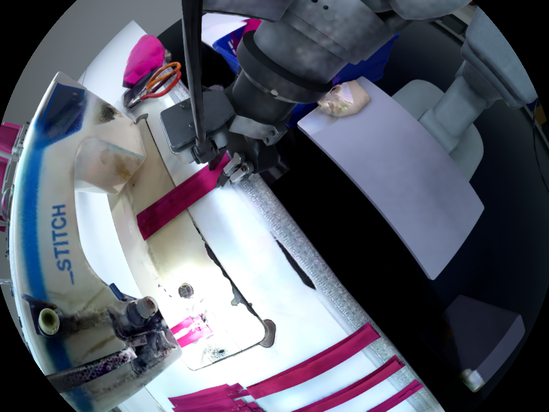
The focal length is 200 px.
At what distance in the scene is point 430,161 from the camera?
1.565 ft

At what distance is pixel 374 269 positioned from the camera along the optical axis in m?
0.873

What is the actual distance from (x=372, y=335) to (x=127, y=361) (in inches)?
10.17

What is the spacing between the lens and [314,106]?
0.656 metres

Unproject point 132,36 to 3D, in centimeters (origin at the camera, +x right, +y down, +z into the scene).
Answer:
(-75.5, -89.7, 56.3)

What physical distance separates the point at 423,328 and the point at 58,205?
140.9cm

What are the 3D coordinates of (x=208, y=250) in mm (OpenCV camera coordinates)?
(-91, 62, 259)

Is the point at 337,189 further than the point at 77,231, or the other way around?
the point at 337,189

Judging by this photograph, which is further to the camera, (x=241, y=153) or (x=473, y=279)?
(x=473, y=279)

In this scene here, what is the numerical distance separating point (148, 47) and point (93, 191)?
1.643 ft

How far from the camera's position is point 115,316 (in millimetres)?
114

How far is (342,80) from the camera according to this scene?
1.889 ft

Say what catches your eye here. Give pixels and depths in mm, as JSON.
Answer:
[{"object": "white sewing machine", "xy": [104, 162], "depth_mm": 236}, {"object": "dark grey box", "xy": [456, 322], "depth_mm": 556}, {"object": "orange handled scissors", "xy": [150, 83], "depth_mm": 351}, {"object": "pink cloth strip", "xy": [168, 213], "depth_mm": 279}]

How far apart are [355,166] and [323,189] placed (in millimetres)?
465

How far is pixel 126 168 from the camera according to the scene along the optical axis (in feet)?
0.965

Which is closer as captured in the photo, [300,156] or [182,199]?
[182,199]

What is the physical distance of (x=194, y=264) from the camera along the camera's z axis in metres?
0.261

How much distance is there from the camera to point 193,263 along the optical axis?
0.261m
